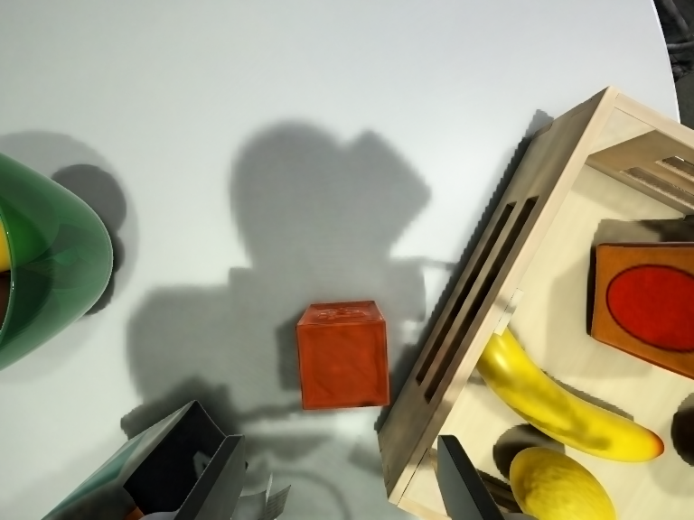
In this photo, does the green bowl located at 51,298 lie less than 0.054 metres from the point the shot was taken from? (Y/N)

N

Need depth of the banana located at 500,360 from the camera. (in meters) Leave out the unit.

0.161

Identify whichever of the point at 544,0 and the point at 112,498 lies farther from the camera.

point at 544,0

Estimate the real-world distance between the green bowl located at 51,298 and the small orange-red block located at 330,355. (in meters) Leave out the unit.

0.157

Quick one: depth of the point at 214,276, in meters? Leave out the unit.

0.197

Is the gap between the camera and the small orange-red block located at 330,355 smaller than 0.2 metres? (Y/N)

Y

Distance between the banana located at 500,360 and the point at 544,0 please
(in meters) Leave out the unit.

0.272

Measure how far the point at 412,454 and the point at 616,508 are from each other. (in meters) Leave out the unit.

0.212

